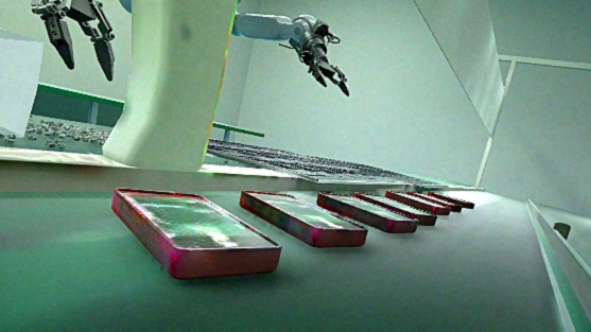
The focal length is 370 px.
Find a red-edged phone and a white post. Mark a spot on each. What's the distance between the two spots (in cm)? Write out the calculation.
Red-edged phone: at (168, 236), depth ≈ 18.5 cm
White post: at (190, 63), depth ≈ 32.5 cm
Offset in the image plane ≈ 14.7 cm
Depth offset = 32.5 − 18.5 = 14.0 cm
Distance = √(offset in the image plane² + depth offset²) = √(14.7² + 14.0²) = 20.3 cm
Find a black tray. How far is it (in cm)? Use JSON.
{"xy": [352, 180], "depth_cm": 65.7}
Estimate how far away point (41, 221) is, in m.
0.204
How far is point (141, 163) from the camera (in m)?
0.314
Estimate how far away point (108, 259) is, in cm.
17.7
